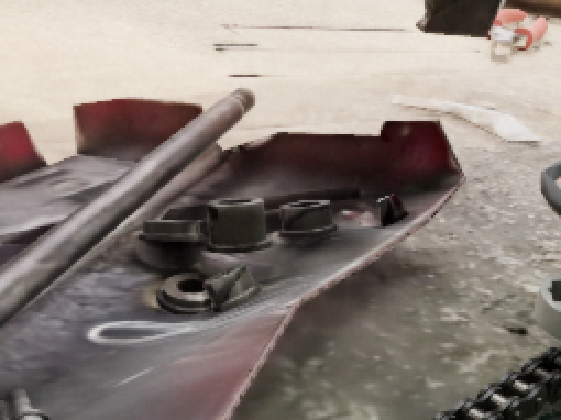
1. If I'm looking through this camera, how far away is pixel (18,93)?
68.6 cm
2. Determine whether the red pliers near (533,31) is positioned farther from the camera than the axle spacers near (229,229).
Yes
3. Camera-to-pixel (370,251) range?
42.2 cm
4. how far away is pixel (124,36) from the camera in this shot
83.7 cm
